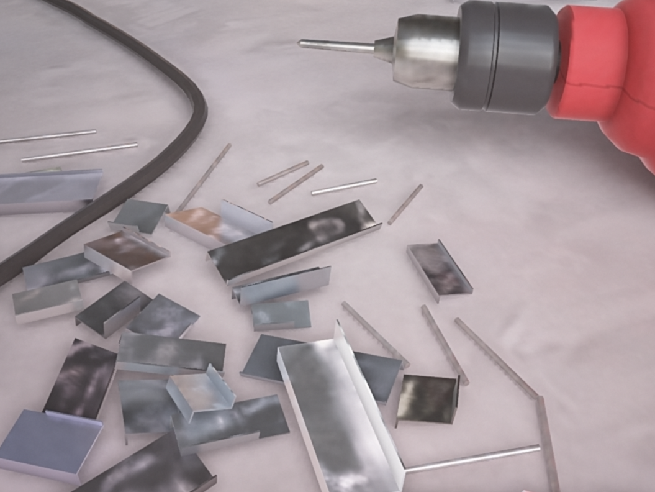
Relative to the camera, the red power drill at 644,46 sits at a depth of 26.8cm.
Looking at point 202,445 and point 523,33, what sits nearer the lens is point 202,445.
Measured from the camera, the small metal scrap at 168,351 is 23.0cm away.
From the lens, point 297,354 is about 22.5cm away.
